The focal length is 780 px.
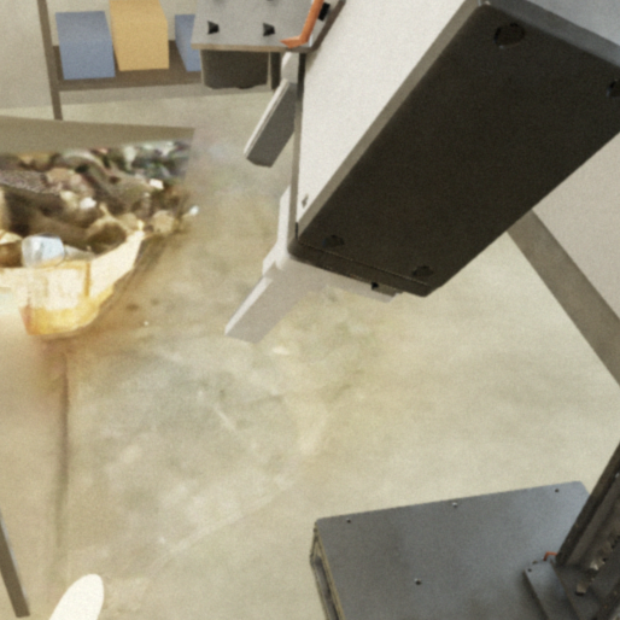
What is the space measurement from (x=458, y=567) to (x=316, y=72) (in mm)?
1271

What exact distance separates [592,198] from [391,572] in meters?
0.834

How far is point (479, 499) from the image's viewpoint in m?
1.475

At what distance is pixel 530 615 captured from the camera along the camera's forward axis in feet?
4.257

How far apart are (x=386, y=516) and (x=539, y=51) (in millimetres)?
1347

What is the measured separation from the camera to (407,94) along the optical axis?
16.2 cm

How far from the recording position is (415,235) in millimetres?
197

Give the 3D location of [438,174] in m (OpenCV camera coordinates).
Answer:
(0.028, -0.030, 0.179)

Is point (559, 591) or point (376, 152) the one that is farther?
point (559, 591)

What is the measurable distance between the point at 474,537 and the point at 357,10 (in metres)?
1.329

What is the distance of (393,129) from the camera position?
0.168 metres

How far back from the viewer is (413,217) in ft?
0.628

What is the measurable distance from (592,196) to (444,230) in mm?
575

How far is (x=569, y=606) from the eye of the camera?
4.273ft

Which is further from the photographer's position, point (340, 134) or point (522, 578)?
point (522, 578)

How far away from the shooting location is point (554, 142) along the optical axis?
0.170 meters

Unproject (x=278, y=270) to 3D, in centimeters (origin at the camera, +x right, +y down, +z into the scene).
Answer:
(-1.0, -1.3, 25.5)

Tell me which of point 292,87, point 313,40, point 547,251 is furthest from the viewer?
point 547,251

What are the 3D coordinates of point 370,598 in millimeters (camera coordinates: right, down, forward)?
(103, 486, 1292)

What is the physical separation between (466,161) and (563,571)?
1.288m

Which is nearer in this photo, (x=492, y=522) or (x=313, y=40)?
(x=313, y=40)

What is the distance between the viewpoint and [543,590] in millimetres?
1321

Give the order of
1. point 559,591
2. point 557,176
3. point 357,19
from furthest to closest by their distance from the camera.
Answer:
point 559,591
point 357,19
point 557,176
